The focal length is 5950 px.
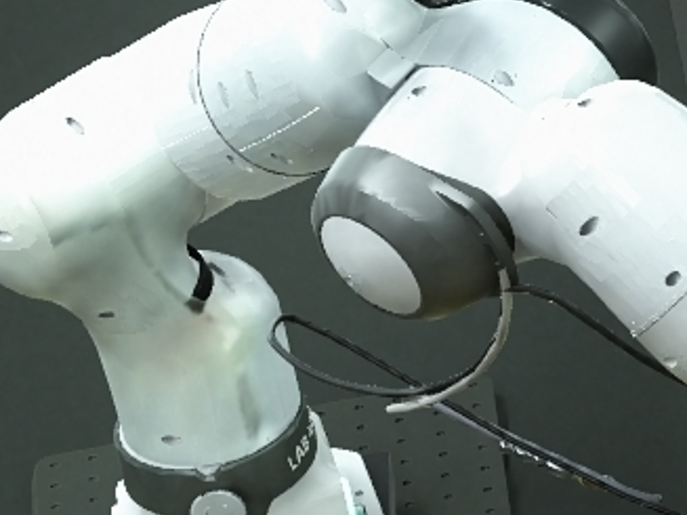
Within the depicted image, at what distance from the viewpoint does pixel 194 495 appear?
11.585 feet

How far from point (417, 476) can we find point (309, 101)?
0.64m

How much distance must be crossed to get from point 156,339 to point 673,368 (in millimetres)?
447

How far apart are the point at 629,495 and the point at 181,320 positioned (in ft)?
0.96

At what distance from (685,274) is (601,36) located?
17.0cm

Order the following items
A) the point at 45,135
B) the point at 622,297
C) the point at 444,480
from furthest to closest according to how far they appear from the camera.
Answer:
the point at 444,480 > the point at 45,135 > the point at 622,297

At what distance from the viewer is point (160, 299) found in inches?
135.62

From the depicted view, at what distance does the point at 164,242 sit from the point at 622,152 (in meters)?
0.43

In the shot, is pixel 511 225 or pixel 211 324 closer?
pixel 511 225

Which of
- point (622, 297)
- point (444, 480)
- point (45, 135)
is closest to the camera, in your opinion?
point (622, 297)

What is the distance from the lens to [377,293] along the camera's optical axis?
315.9cm

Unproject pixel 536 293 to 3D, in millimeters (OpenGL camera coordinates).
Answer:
(102, -19, -3137)

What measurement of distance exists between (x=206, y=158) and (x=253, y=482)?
29.5cm

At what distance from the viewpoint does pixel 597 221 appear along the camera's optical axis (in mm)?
3094

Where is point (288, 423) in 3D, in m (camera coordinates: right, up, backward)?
(-0.033, -0.099, -3.542)

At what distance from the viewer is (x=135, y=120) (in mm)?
3409

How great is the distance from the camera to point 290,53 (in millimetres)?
3200

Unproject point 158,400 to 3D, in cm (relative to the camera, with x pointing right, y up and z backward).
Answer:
(-10.9, -8.4, -350.2)

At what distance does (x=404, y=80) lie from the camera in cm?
321.6

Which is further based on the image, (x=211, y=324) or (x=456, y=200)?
(x=211, y=324)

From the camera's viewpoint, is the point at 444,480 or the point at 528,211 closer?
the point at 528,211

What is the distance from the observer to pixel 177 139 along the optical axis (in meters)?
3.31

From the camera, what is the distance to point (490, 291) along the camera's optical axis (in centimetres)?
315.4
